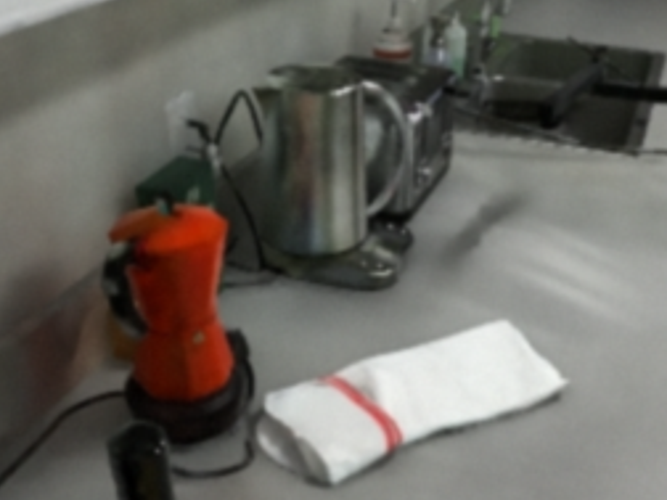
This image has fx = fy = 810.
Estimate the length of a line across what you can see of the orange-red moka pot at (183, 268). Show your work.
Actual size: about 21.1 cm
Opposite edges: (161, 190), (169, 399)
Size in pixels = sqrt((169 - 161)^2 + (399 - 190)^2) = 209 px
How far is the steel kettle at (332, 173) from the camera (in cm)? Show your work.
Actual size: about 24.8 cm
Opposite edges: (327, 64), (337, 253)
Size in pixels = sqrt((337 - 327)^2 + (253 - 64)^2) = 189 px
Distance from the camera = focal length * actual size / size in pixels = 810 * 24.8 / 189 = 106.3 cm
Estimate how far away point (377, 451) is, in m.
0.814
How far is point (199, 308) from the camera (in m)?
0.789
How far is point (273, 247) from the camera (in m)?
1.124
